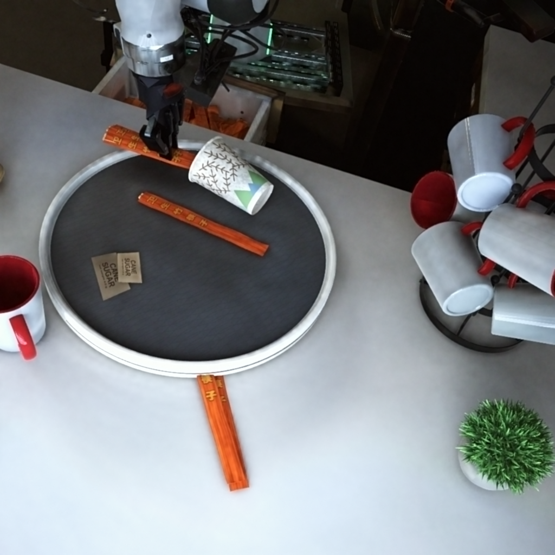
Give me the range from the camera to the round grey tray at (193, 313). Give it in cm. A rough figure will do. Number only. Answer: 86
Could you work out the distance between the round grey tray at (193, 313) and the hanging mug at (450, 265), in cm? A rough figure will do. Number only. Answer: 37
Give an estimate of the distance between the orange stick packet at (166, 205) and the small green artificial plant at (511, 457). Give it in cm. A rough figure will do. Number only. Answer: 63
